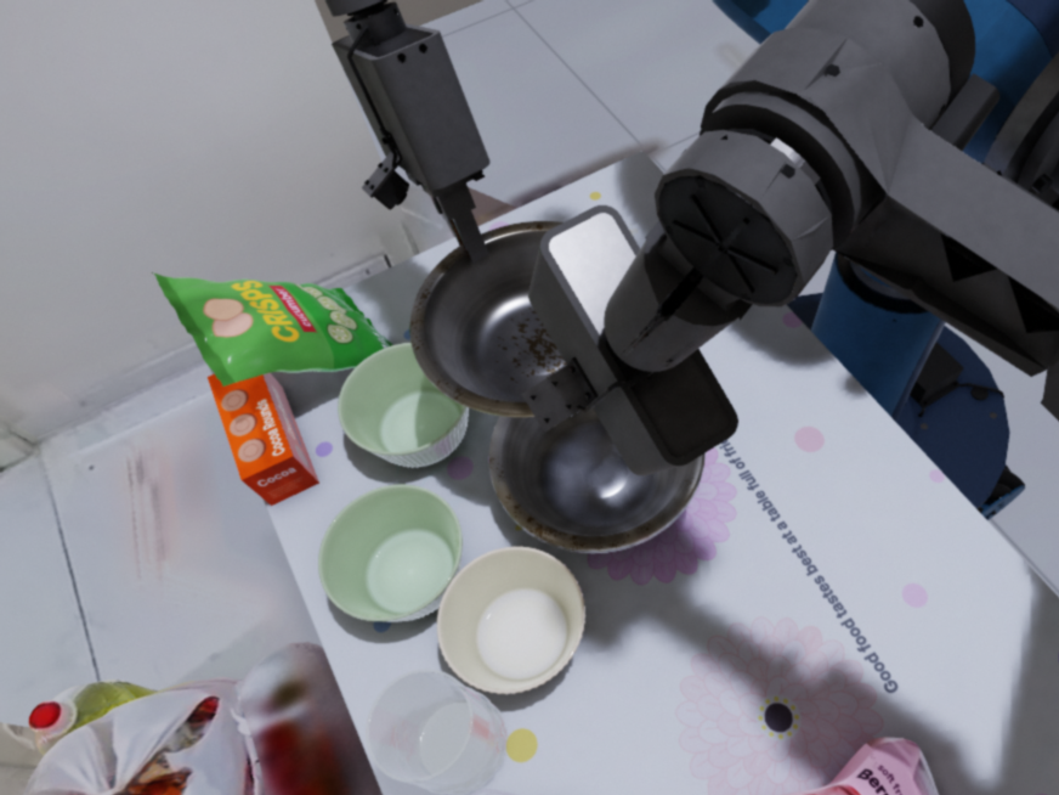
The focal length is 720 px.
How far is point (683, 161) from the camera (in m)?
0.22
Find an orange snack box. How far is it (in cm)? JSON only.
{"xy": [276, 479], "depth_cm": 64.9}
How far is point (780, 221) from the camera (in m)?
0.20
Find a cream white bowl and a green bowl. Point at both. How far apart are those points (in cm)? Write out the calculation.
Cream white bowl: at (498, 642), depth ≈ 60.0 cm
Green bowl: at (396, 557), depth ≈ 63.8 cm
Gap in the image plane ≈ 11.7 cm
Depth gap = 63.8 - 60.0 = 3.8 cm
Distance = √(gap in the image plane² + depth gap²) = √(11.7² + 3.8²) = 12.3 cm
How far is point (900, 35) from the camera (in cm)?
21.5
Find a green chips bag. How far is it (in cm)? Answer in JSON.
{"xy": [225, 331], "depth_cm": 61.8}
